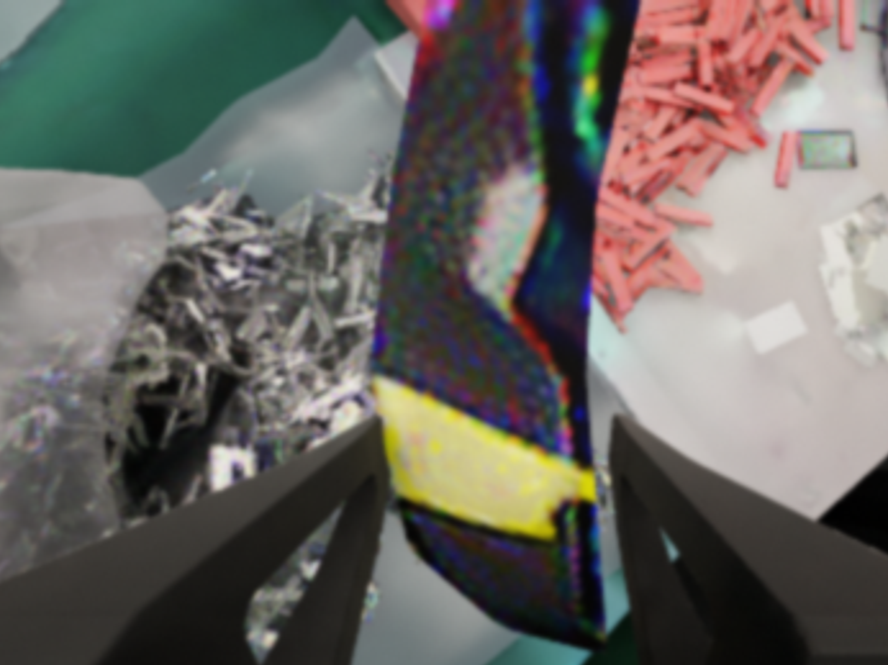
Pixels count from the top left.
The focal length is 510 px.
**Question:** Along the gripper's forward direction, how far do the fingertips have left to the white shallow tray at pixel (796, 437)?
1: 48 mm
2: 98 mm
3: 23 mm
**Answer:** 2

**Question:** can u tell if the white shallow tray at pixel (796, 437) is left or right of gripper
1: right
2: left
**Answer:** 1

